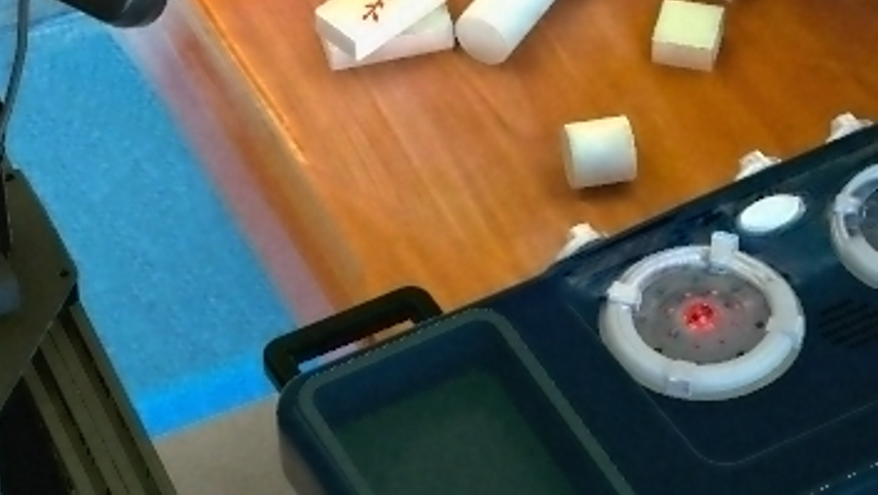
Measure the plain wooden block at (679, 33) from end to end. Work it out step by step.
Real size ≈ 3.2 cm
Edge pixels: (654, 29), (721, 40)
Size in the image = sqrt((721 - 654)^2 + (40 - 29)^2) = 68 px
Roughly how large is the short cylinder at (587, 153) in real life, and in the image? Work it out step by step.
Real size ≈ 3.4 cm
Edge pixels: (562, 157), (633, 146)
Size in the image = sqrt((633 - 562)^2 + (157 - 146)^2) = 72 px
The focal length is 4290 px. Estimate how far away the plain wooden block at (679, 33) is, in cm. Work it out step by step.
Distance from the camera = focal length * real size / size in the image = 4290 * 3.2 / 68 = 201.9 cm
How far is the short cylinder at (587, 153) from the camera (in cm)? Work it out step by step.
Distance from the camera = focal length * real size / size in the image = 4290 * 3.4 / 72 = 202.6 cm
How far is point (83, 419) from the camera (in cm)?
191.4
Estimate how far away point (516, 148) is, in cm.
202.2
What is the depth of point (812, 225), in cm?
191.9
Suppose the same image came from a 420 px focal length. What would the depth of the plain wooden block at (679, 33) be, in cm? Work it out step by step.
Distance from the camera = focal length * real size / size in the image = 420 * 3.2 / 68 = 19.8 cm
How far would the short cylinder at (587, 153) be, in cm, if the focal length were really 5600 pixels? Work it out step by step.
Distance from the camera = focal length * real size / size in the image = 5600 * 3.4 / 72 = 264.4 cm
